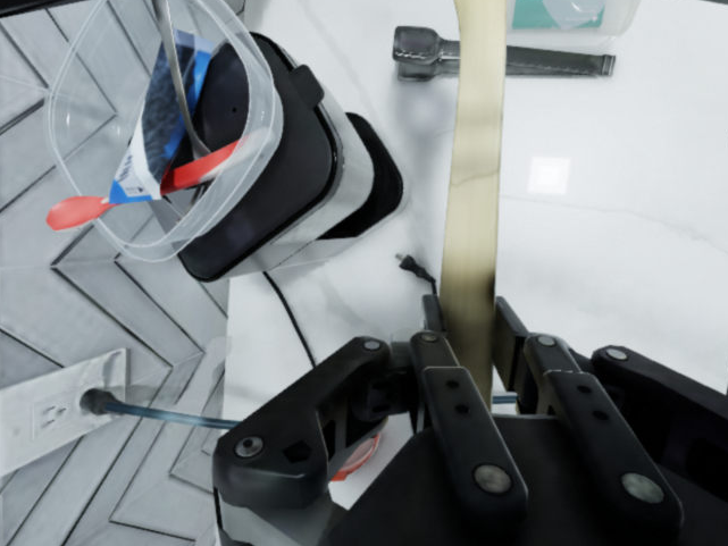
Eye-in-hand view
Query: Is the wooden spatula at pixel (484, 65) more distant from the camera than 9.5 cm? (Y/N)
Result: Y
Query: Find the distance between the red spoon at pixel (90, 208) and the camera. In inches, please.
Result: About 10.7 in from the camera.
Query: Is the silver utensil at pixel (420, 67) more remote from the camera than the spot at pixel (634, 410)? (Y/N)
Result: Y
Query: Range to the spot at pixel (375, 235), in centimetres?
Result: 52.6 cm or so.
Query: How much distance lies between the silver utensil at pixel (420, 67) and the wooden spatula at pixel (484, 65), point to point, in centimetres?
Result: I get 38.2 cm.
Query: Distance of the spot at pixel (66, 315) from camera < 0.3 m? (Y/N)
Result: N
